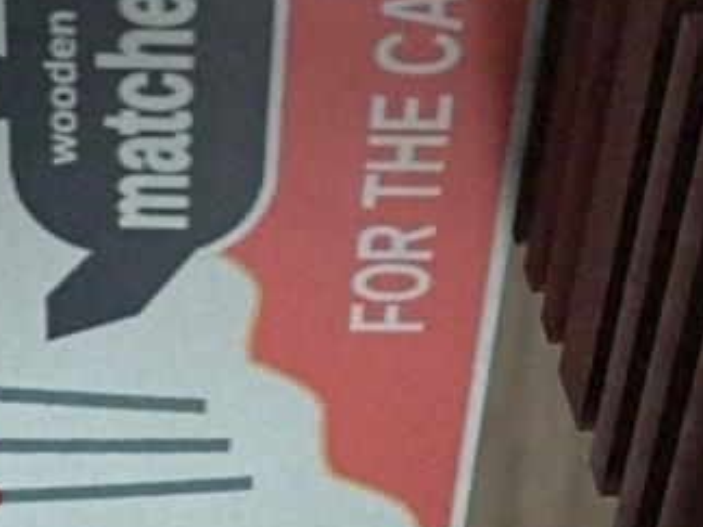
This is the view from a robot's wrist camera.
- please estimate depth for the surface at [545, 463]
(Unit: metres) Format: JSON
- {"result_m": 0.129}
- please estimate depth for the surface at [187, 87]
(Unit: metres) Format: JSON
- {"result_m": 0.071}
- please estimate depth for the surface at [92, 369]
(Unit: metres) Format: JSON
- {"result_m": 0.079}
